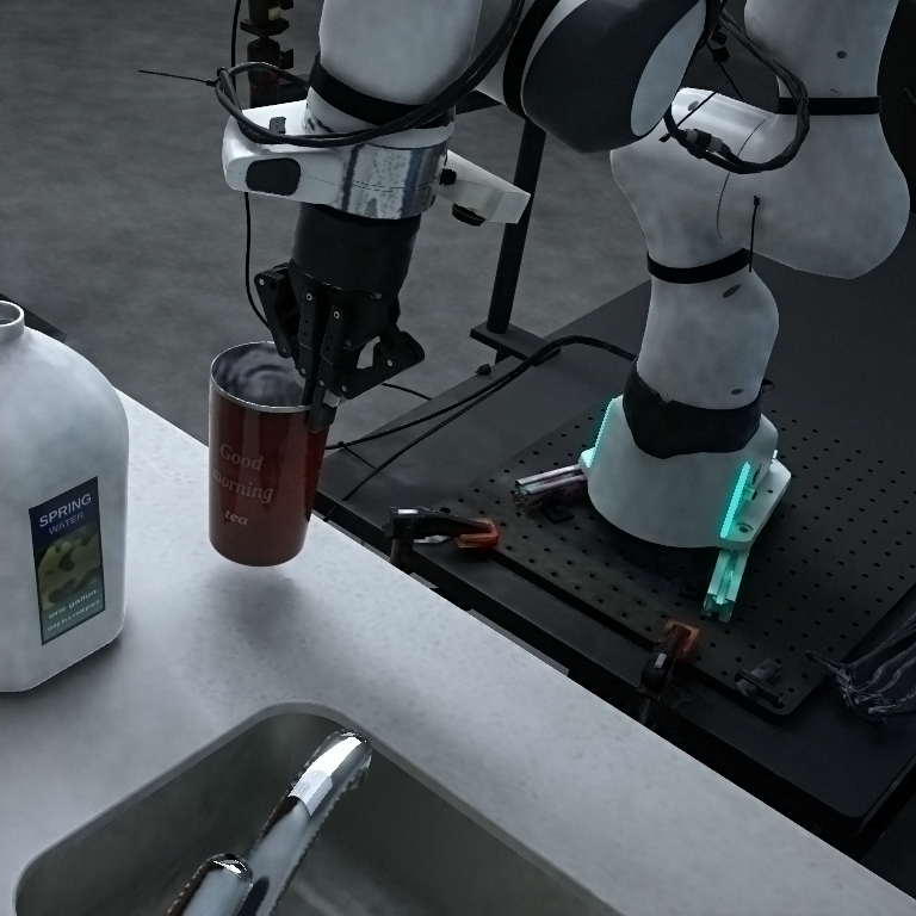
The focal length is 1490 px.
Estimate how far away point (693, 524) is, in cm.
135.5
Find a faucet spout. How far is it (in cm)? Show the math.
Pixel: (294, 824)
Opposite edges: (275, 807), (317, 836)
Apparent size = √((317 − 275)² + (836 − 807)²) = 51 px
Physical size ≈ 2.6 cm
Distance from the camera = focal length × physical size ÷ apparent size = 1490 × 2.6 ÷ 51 = 76.0 cm
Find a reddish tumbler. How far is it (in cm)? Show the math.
Pixel: (284, 480)
Opposite edges: (269, 342), (269, 566)
Apparent size = 566 − 342 = 224 px
Physical size ≈ 16.0 cm
Distance from the camera = focal length × physical size ÷ apparent size = 1490 × 16.0 ÷ 224 = 106.4 cm
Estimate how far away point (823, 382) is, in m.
1.74
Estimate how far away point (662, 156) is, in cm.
122.3
